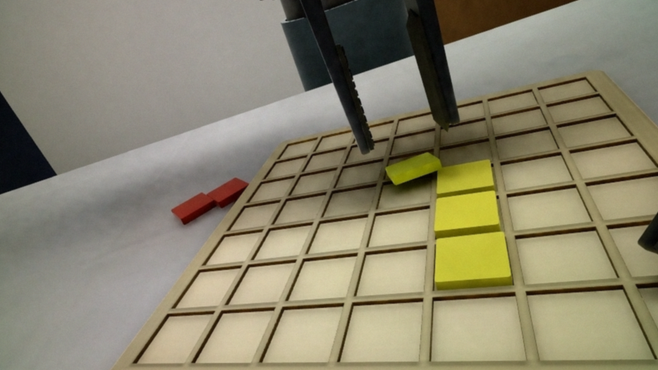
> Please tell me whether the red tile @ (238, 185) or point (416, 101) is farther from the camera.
Point (416, 101)
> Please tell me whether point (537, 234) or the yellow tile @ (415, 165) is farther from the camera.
The yellow tile @ (415, 165)
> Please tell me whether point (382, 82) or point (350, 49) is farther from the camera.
Point (350, 49)
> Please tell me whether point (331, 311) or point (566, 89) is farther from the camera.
Point (566, 89)
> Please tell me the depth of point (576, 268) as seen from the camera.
Around 14 centimetres
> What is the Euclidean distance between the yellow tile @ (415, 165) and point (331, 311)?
Around 9 centimetres
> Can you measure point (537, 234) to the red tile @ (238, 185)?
Around 20 centimetres
